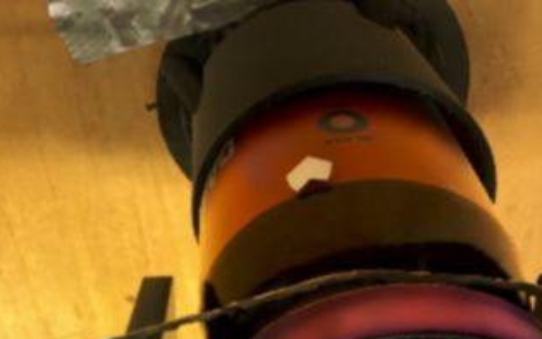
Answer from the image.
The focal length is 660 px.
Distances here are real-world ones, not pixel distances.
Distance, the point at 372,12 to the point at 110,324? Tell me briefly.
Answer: Around 6.9 inches, point to point.
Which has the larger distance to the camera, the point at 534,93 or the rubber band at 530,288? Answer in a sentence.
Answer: The point at 534,93, it's more distant.
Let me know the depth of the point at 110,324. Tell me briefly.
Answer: Depth: 11.2 inches.
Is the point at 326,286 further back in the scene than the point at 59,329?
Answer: no
